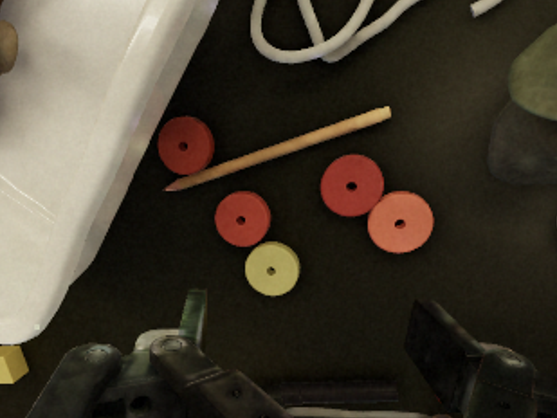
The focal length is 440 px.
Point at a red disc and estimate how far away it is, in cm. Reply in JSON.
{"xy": [359, 197], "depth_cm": 26.5}
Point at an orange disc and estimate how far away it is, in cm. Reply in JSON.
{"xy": [381, 231], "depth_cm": 26.8}
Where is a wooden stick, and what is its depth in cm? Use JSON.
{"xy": [262, 155], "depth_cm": 27.7}
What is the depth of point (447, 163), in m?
0.255
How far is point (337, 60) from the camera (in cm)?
24.7
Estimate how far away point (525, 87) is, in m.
0.186
